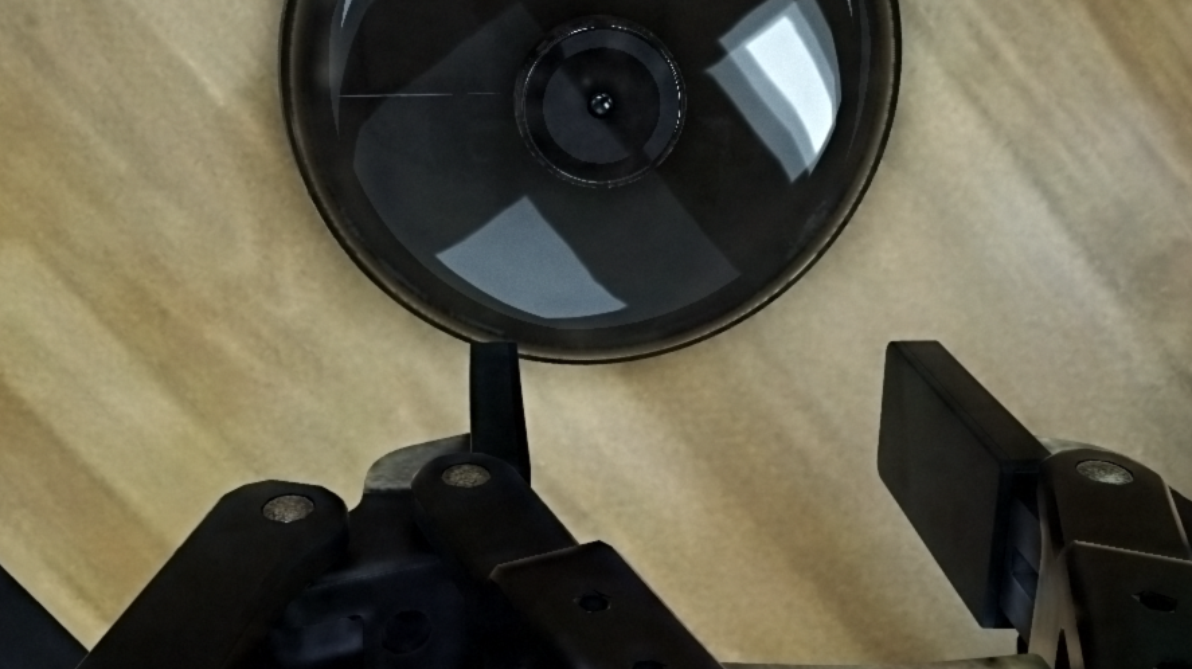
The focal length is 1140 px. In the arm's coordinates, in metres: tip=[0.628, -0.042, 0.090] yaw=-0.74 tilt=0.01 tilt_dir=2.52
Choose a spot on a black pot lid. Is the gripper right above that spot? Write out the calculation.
Black pot lid: at (647, 71)
Spot straight below the gripper: (642, 267)
Gap right in the picture ≈ -0.002 m
Gap up in the picture ≈ 0.041 m
Picture right, in the arm's axes = (cos(yaw), sin(yaw)) = (cos(-0.74), sin(-0.74)) = (0.738, -0.674)
Picture up, in the arm's axes = (-sin(yaw), cos(yaw)) = (0.674, 0.738)
Move = gap right · picture right + gap up · picture up = -0.002 · (0.738, -0.674) + 0.041 · (0.674, 0.738) = (0.026, 0.032) m
Goal = tip + move = (0.628, -0.042) + (0.026, 0.032) = (0.654, -0.010) m
Length of the move = √(0.026² + 0.032²) = 0.041 m
Lined up (within 0.02 m)? 0.041 ≥ 0.02, so no
